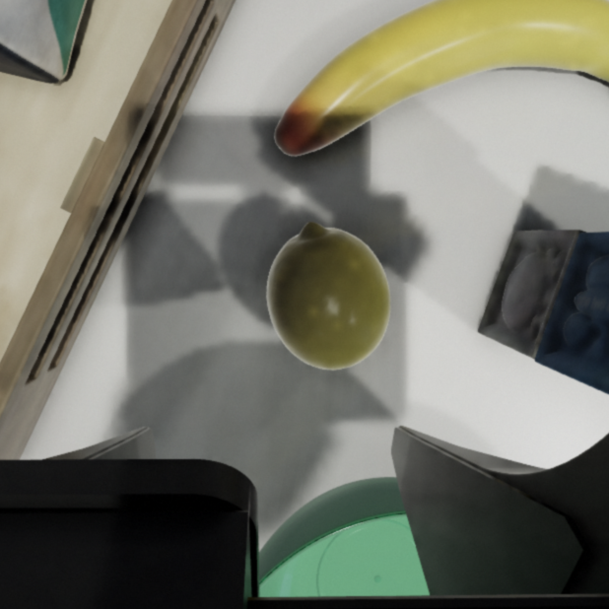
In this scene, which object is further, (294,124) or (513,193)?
(513,193)

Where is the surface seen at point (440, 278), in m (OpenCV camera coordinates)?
(0.067, -0.014, 0.254)

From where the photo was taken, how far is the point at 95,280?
0.230 metres

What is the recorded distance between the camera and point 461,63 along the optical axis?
0.693ft

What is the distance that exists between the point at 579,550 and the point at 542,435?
0.700 ft

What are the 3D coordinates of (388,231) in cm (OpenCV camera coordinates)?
(4.1, -3.7, 24.9)

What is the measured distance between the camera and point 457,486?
0.113 metres

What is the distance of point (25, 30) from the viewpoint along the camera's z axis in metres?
0.174

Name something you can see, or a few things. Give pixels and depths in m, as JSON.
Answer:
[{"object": "lemon", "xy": [350, 301], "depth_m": 0.199}, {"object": "dark blue block", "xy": [607, 299], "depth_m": 0.175}, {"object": "gray block", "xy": [518, 275], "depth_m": 0.234}, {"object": "toy banana", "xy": [461, 35], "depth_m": 0.203}]

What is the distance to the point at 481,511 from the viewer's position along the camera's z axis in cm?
10.2

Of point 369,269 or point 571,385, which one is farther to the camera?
point 571,385

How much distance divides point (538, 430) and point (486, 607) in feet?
0.818

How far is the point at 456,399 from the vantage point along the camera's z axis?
262mm

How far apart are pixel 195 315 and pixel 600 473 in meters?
0.202

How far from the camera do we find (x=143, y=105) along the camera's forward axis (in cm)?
18.3

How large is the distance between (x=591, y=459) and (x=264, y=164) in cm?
20.1

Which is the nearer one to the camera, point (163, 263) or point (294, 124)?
point (294, 124)

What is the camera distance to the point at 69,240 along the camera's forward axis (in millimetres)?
188
